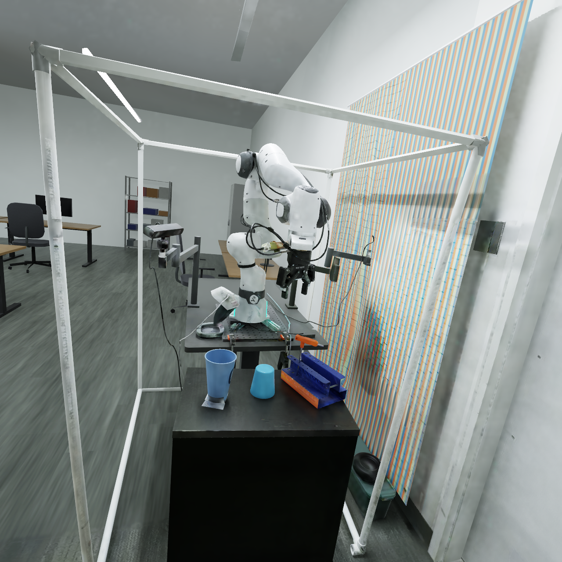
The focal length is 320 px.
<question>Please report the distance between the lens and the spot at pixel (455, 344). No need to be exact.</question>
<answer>I'd say 5 ft.</answer>
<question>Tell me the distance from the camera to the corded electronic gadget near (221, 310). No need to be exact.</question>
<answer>Roughly 4 ft from the viewpoint.</answer>
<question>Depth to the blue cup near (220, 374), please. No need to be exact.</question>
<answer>It's roughly 3 ft from the lens.</answer>
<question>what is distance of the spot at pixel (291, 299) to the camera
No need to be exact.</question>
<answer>6 ft.</answer>
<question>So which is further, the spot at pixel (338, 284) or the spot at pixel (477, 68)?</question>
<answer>It's the spot at pixel (338, 284).</answer>
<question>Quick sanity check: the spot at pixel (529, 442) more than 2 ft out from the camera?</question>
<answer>yes</answer>
